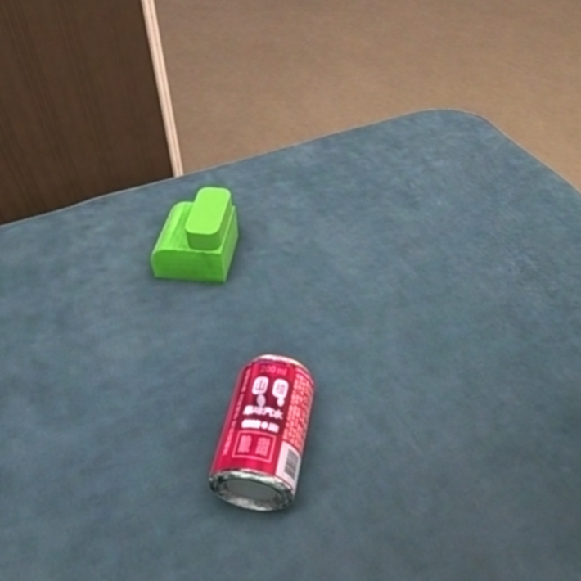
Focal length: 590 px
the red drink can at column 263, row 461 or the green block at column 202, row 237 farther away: The green block.
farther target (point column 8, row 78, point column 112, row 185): Point column 112, row 185.
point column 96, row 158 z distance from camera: 1.327 metres.
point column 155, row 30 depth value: 1.208 metres.
